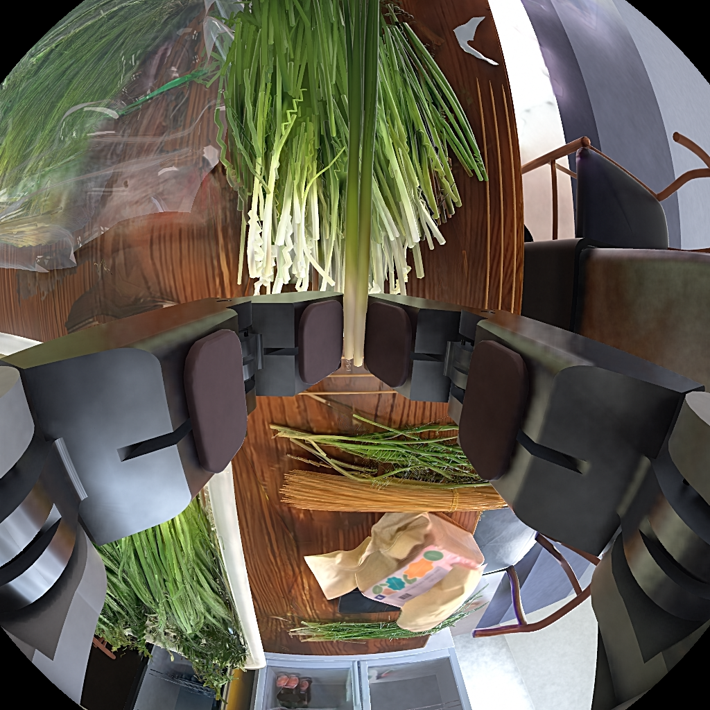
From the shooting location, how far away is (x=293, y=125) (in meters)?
0.17

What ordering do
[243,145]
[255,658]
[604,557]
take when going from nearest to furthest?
[604,557] → [243,145] → [255,658]

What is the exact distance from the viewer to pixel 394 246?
7.60 inches

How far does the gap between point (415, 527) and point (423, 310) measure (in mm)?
277

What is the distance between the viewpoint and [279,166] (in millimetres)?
178

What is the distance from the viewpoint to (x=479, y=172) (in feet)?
0.70

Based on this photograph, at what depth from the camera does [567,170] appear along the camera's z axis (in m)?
0.65

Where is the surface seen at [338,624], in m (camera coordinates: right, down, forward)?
(-0.028, 0.450, 0.375)

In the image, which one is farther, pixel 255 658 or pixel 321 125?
pixel 255 658

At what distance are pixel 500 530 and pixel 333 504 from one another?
29.67 inches

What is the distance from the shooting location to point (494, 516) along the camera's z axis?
721mm

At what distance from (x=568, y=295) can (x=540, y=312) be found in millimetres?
47

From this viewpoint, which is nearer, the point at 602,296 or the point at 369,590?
the point at 602,296

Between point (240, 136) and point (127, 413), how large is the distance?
0.20 m

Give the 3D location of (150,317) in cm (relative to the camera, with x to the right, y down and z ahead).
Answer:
(-4.8, -0.9, 6.0)

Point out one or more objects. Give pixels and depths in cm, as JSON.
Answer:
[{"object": "loose green onion leaves", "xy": [399, 456], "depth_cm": 27.8}, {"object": "chair", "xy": [641, 222], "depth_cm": 51.4}]

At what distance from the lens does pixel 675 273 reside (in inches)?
4.50

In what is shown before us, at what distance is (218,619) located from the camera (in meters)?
0.25
